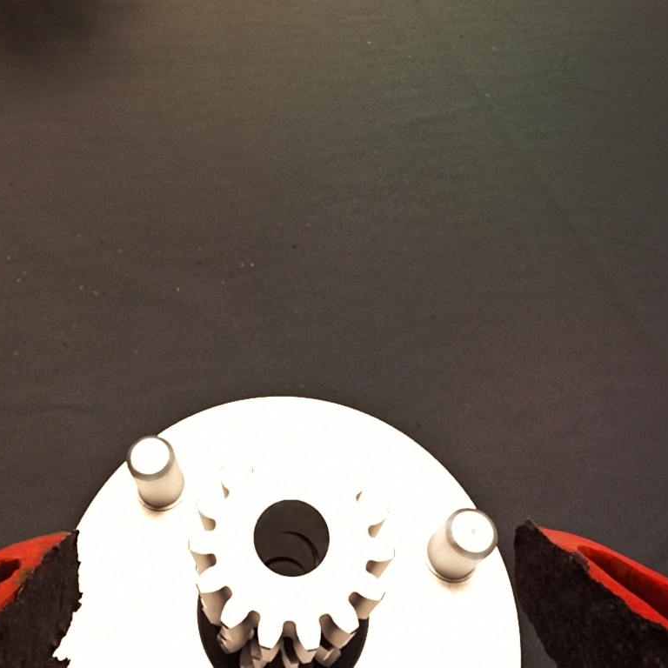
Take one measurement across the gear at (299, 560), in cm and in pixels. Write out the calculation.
Actual size ≈ 3.8 cm
Opposite edges: (246, 476), (349, 640)
Size in pixels = √((349 - 246)² + (640 - 476)²) = 194 px
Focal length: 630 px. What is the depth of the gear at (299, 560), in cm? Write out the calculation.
Depth = focal length · actual size / size in pixels = 630 · 3.8 / 194 = 12.3 cm
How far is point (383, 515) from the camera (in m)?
0.13
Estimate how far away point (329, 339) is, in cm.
24.4
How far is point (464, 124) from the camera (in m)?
0.31
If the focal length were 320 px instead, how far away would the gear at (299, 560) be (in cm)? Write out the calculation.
Depth = focal length · actual size / size in pixels = 320 · 3.8 / 194 = 6.3 cm
